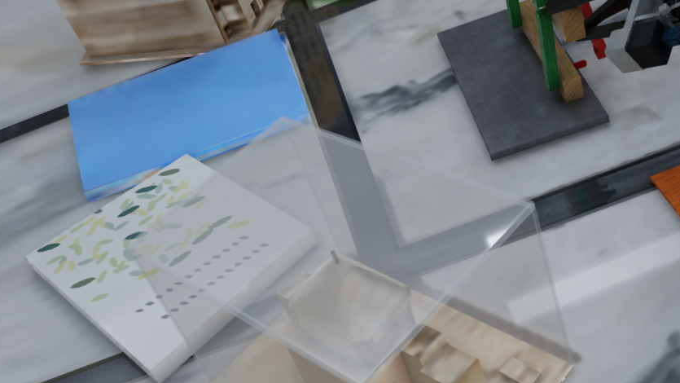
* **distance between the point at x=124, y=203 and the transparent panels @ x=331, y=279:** 52 cm
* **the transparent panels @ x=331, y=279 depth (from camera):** 68 cm
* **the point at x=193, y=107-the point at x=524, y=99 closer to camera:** The point at x=524, y=99
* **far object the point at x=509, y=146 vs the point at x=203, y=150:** The point at x=203, y=150
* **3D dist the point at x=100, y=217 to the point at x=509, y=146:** 48 cm
